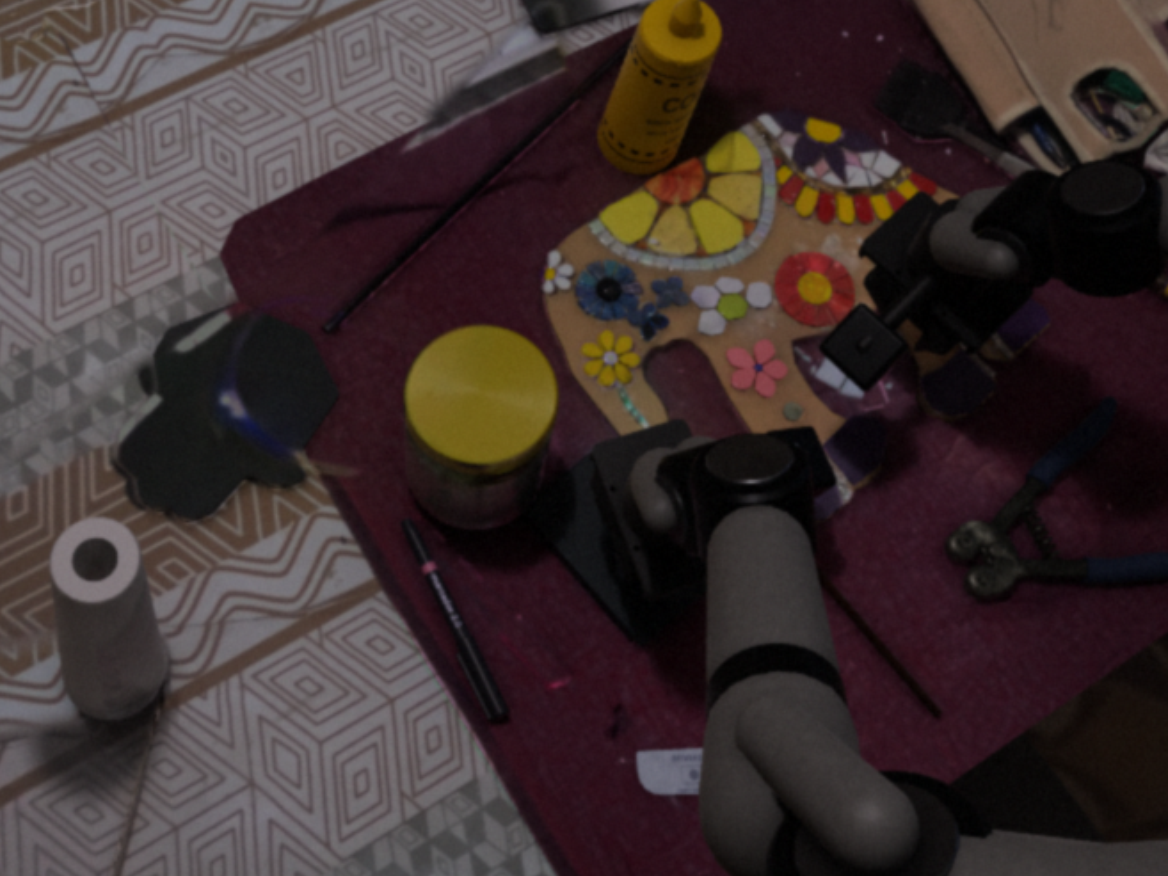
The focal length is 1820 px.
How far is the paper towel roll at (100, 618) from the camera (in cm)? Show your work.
Physical size ≈ 5.6 cm
Opposite edges: (55, 625), (154, 611)
Size in pixels = sqrt((154 - 55)^2 + (625 - 611)^2) = 100 px
Distance = focal length * physical size / size in pixels = 1820 * 5.6 / 100 = 101.9 cm
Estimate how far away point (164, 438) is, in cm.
122.5
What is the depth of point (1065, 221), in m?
1.033
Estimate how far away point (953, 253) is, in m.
1.126
